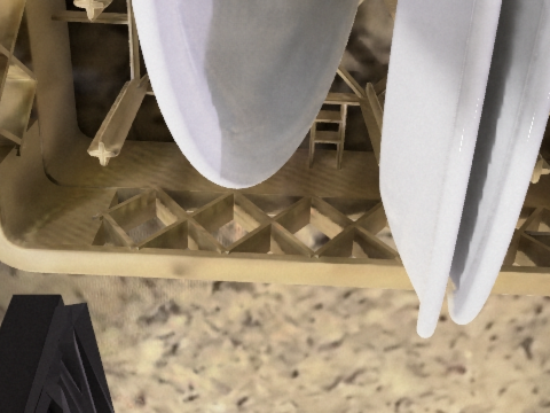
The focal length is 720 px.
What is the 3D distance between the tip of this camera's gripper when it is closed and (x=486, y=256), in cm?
7.1

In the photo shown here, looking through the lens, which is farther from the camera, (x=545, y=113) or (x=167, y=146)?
(x=167, y=146)

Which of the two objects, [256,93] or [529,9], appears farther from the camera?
[256,93]

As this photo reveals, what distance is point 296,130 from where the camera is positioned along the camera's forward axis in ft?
0.853

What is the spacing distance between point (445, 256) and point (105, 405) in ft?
0.280

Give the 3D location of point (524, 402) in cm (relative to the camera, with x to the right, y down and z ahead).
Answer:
(16.2, 12.7, 46.5)

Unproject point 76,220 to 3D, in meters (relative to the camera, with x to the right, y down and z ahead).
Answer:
(-0.086, 0.006, 0.311)

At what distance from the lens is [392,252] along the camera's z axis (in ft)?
0.968

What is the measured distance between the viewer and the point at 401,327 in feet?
1.438

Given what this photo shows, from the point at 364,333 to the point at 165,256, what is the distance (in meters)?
0.189

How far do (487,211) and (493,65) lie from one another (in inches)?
1.35

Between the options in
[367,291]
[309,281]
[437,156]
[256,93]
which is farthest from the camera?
[367,291]

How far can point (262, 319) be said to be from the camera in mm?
438

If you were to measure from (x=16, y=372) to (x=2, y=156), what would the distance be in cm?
21.6

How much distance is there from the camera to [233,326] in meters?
0.441

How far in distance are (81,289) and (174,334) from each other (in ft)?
0.204

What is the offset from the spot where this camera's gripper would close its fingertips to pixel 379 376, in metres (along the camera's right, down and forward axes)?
(0.057, 0.086, 0.351)

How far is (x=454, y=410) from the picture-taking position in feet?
1.542

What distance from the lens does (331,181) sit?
35.1 cm

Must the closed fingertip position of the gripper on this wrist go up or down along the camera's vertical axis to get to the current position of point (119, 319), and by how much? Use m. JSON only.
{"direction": "down", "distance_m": 0.046}

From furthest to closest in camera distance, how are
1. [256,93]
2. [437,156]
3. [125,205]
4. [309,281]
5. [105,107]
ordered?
[105,107] → [125,205] → [309,281] → [256,93] → [437,156]

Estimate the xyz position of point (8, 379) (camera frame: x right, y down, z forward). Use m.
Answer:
(-0.033, 0.021, 0.088)

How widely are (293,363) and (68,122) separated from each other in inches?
8.01

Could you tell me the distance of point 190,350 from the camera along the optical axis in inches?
17.73

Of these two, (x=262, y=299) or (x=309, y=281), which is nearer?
(x=309, y=281)

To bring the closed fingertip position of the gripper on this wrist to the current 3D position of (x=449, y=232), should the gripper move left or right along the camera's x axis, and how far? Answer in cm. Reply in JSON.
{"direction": "right", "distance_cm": 2.8}

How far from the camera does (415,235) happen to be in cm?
18.6
